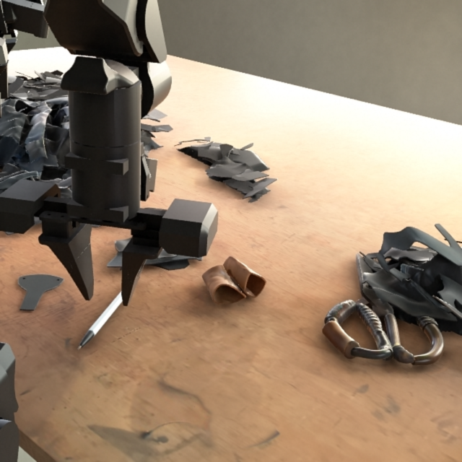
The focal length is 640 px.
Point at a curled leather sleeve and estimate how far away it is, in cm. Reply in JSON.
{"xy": [250, 282], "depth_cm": 71.6}
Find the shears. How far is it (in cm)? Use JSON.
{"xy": [392, 345], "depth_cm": 61.7}
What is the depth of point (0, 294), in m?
0.672
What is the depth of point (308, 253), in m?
0.809
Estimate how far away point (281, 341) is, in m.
0.628
